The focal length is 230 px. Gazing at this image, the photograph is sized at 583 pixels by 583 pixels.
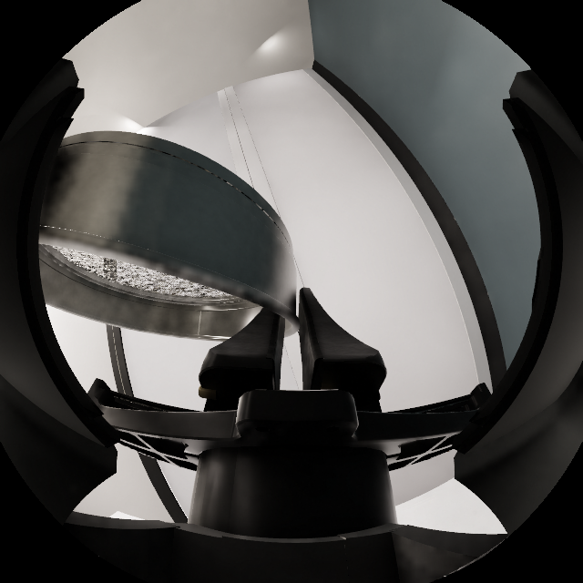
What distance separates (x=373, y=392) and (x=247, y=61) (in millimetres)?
1993

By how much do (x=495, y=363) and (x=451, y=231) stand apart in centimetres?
58.5

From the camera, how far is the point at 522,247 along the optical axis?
1.371ft

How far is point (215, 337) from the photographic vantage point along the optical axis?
0.674 feet

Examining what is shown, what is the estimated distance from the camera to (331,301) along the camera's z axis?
78.8 centimetres

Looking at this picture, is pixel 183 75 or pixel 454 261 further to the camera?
pixel 183 75

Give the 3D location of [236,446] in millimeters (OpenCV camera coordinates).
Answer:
(-12, 34, 40)

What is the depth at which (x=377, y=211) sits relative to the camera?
33.19 inches

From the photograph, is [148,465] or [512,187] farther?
[148,465]

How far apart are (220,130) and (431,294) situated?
1393 millimetres

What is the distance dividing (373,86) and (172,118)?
1.41 m

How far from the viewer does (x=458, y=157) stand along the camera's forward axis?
1.790 feet

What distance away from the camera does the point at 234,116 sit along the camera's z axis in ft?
3.52

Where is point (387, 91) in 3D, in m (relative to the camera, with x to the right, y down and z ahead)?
(0.451, -0.937, 0.694)

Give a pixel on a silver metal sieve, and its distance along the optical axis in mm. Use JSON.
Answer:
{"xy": [229, 244], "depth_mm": 61}

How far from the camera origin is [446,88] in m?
0.40

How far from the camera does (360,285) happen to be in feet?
2.59

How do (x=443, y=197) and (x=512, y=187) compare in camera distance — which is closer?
(x=512, y=187)
